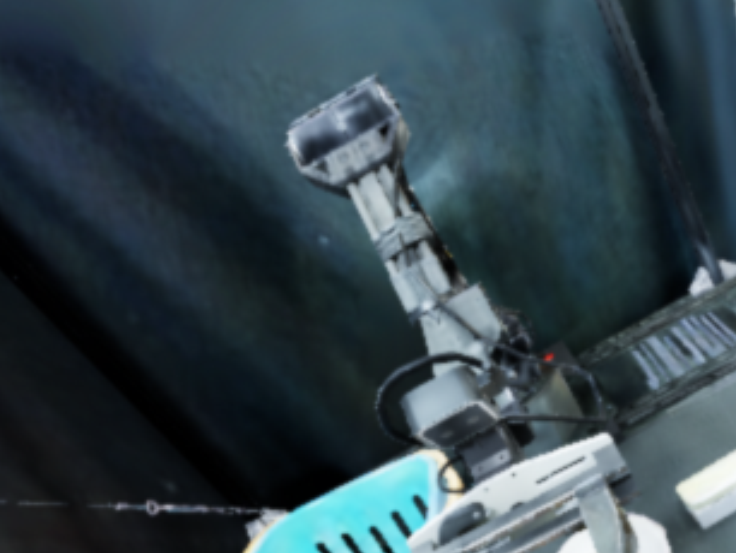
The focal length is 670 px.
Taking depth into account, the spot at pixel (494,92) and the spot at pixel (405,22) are 125 millimeters apart.
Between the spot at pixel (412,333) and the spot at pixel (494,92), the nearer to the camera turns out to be the spot at pixel (494,92).
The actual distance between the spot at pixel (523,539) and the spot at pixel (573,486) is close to 52 millimeters.
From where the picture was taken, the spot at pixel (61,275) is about 918 millimeters away.
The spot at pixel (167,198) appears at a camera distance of 878 millimeters.
